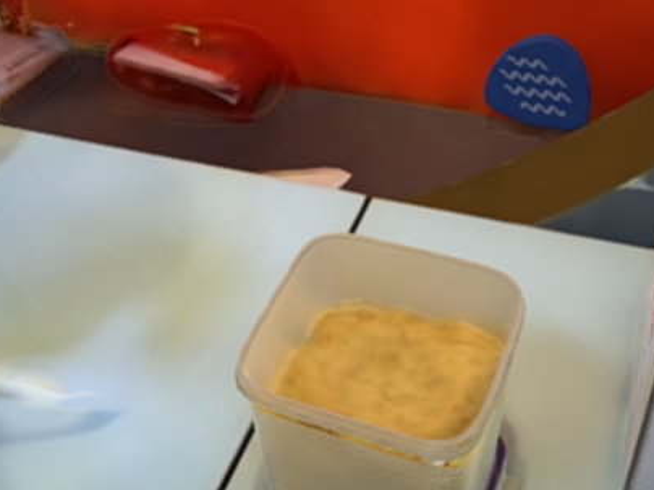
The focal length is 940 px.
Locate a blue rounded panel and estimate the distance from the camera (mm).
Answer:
(560, 96), 1493 mm

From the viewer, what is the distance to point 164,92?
63.35 inches

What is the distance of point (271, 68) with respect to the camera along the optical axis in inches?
63.43

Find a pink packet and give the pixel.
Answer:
[8,46]

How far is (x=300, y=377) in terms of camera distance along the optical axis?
437 mm

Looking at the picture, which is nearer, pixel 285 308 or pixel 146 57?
pixel 285 308

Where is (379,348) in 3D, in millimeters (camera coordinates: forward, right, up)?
(455, 25, -50)

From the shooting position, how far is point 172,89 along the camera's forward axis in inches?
62.98

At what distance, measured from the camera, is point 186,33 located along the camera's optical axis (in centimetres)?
160.5

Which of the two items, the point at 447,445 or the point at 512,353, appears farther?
the point at 512,353

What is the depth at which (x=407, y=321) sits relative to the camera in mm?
461

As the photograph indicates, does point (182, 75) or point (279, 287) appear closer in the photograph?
point (279, 287)

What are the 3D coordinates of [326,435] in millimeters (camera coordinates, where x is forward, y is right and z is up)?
(388, 0, -79)

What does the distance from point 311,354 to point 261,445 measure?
1.93 inches

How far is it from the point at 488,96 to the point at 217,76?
1.476ft

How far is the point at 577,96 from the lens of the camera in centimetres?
148.3

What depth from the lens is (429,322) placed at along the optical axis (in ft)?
1.506

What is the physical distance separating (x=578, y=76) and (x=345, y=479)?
1176 millimetres

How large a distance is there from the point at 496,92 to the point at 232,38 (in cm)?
45.2
